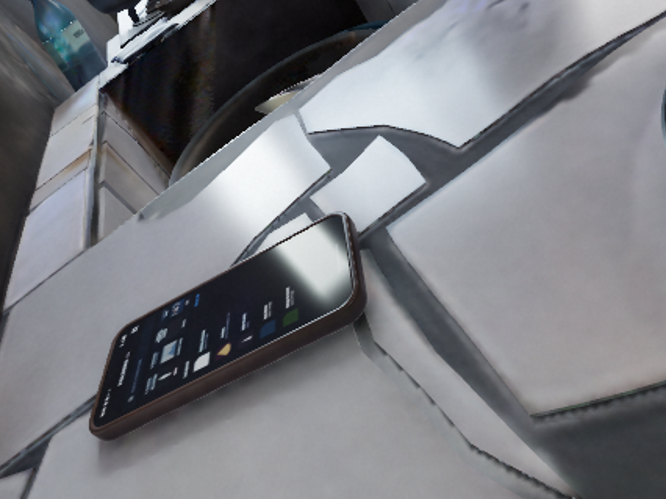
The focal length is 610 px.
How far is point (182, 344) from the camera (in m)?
0.34
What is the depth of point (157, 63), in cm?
102.6
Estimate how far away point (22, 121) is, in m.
0.91
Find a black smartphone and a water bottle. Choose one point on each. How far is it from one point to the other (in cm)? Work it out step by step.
Black smartphone: at (279, 287), depth ≈ 33.1 cm
Water bottle: at (50, 13), depth ≈ 109.6 cm
Difference across the image ≈ 67.4 cm
Depth difference = 109.6 − 33.1 = 76.5 cm
Total distance = √(difference across the image² + depth difference²) = √(67.4² + 76.5²) = 102.0 cm
